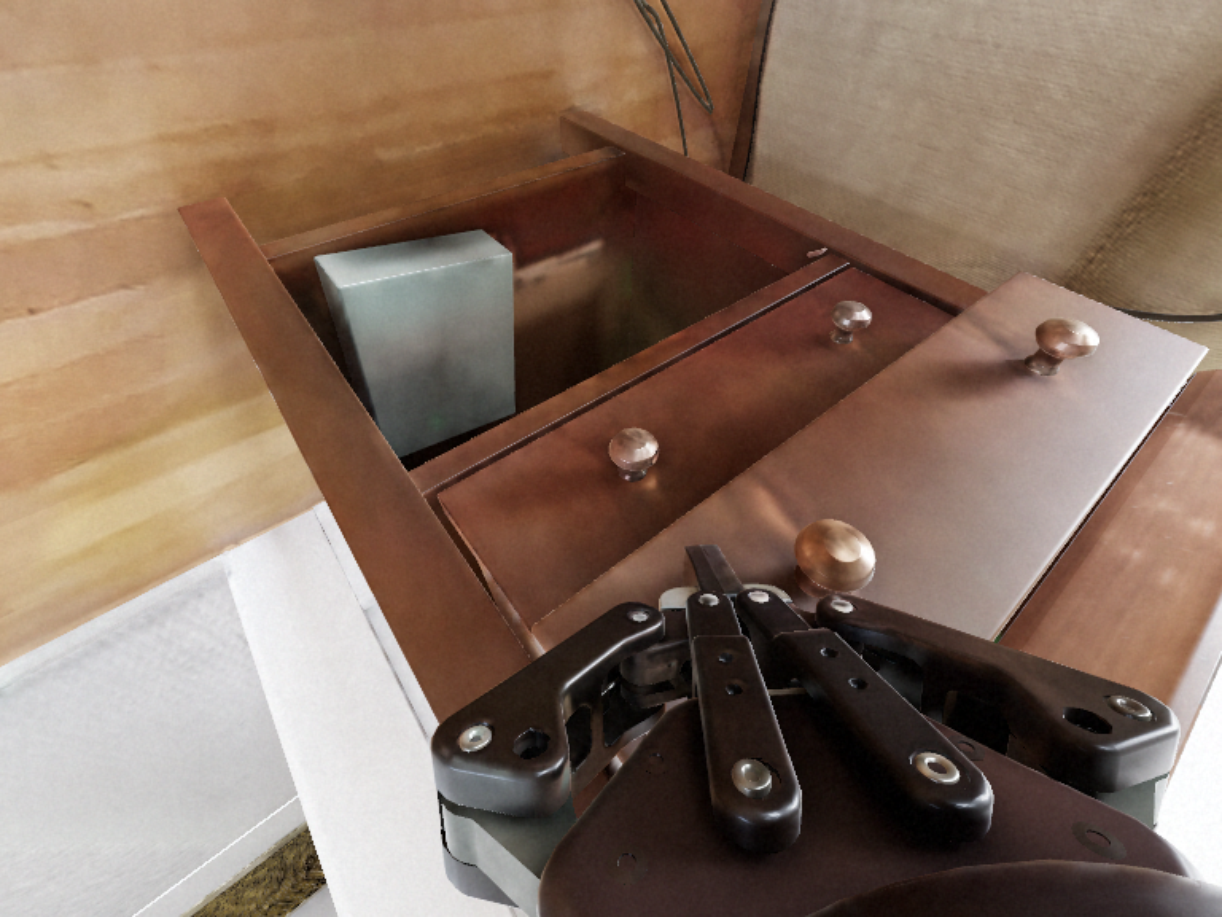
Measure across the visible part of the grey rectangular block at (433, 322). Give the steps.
Actual size ≈ 20.3 cm
Endpoints: (408, 242), (467, 431)
Apparent size = √((467 - 408)² + (431 - 242)²) = 198 px
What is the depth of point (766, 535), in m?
0.184
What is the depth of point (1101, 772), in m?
0.074
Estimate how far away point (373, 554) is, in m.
0.220
